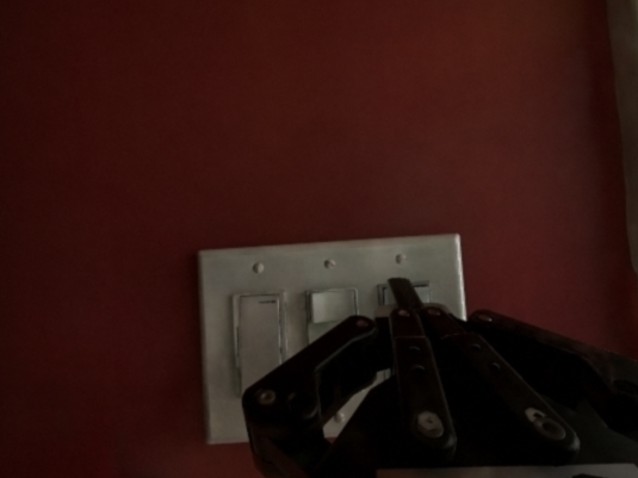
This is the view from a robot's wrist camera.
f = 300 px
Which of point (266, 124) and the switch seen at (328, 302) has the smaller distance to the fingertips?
the switch seen at (328, 302)
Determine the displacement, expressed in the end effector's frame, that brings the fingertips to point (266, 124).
left by 8.1 cm, up by 9.2 cm and forward by 6.8 cm
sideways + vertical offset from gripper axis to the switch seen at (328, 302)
left by 3.9 cm and down by 1.3 cm
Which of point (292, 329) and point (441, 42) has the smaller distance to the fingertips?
point (292, 329)
